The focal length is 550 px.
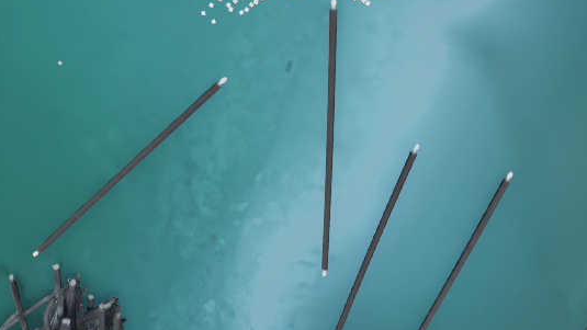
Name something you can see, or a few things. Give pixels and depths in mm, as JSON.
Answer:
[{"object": "thin dark rod", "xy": [325, 234], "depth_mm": 189}]

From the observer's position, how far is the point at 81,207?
0.607 feet

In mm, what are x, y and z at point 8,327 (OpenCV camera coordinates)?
(-107, 60, 208)

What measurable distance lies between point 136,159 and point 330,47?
2.82 inches

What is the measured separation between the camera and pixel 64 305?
0.21 meters

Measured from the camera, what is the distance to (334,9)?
150 millimetres

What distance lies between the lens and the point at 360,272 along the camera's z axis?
0.649ft

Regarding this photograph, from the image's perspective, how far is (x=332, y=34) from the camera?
0.503 ft

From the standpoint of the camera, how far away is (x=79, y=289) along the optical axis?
203 millimetres

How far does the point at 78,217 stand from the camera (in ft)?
0.61

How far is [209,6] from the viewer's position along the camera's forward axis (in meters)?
0.15

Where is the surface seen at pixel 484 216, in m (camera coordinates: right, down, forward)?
(0.063, 0.016, 0.185)
